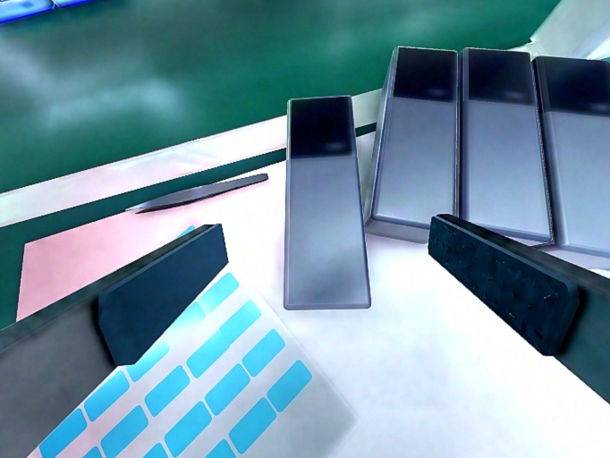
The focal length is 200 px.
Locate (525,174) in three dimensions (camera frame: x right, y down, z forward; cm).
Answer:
(14.8, -3.7, 12.6)

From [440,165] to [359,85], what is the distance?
15.9 cm

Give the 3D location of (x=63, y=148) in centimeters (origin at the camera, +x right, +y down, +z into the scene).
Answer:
(-28.1, -9.7, 25.1)

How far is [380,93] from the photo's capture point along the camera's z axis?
0.684 feet

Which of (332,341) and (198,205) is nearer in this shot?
(332,341)

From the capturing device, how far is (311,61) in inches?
9.62

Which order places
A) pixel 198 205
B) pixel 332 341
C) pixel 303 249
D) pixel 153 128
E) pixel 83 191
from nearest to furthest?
pixel 303 249 < pixel 332 341 < pixel 198 205 < pixel 83 191 < pixel 153 128

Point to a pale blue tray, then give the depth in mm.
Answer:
(21,3), 309 mm

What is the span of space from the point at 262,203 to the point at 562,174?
220mm

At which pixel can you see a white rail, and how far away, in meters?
(146, 172), 0.216 meters

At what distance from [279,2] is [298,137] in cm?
28.7

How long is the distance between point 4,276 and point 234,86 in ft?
0.953

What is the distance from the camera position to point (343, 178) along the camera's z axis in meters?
0.141

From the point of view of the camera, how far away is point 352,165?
142 millimetres

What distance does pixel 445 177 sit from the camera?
0.434 feet

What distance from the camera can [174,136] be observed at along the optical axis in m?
0.238

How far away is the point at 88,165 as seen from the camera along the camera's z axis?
240 mm

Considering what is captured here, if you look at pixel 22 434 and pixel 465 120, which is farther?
pixel 465 120

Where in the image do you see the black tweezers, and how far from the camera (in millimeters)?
(220,189), 191 millimeters

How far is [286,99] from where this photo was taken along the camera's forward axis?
234 millimetres
